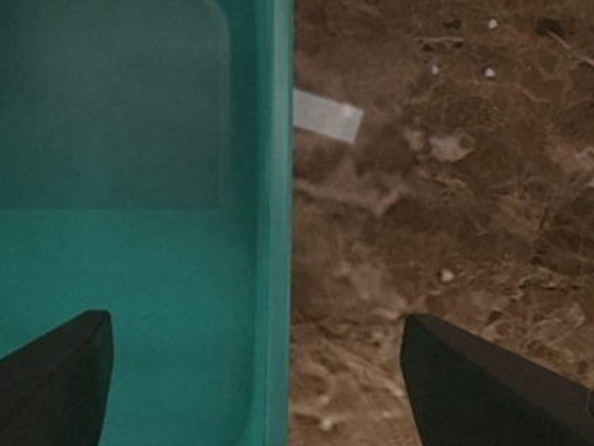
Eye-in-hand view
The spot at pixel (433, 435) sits 9.4 cm from the camera.
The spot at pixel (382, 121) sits 26.1 cm from the camera.
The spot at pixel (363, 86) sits 26.3 cm from the camera.
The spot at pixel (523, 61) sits 26.8 cm from the camera.
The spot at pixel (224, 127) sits 25.2 cm from the camera.
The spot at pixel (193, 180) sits 24.8 cm from the camera.
